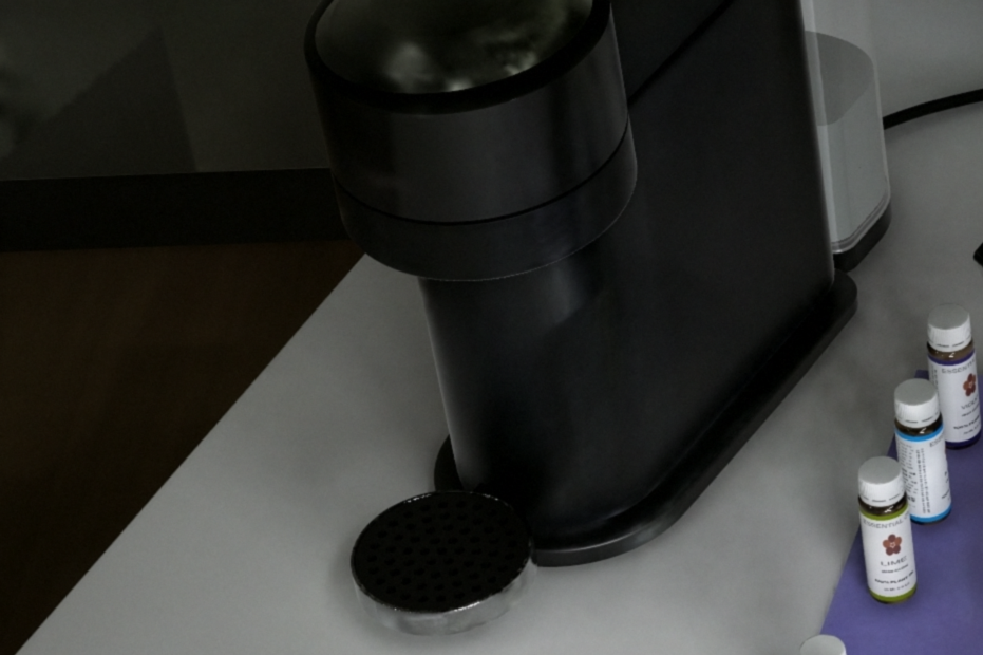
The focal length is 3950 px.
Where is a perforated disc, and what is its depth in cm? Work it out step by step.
Pixel: (424, 568)
Endpoints: (353, 580), (534, 544)
Size in the image = sqrt((534 - 353)^2 + (580 - 544)^2) = 185 px
Real size: about 8.9 cm
Depth = focal length * real size / size in the image = 3950 * 8.9 / 185 = 190.0 cm
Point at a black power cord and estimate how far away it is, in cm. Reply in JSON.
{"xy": [929, 107], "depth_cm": 219.7}
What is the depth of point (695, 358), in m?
1.97
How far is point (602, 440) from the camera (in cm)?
192.7
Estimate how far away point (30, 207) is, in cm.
342.3
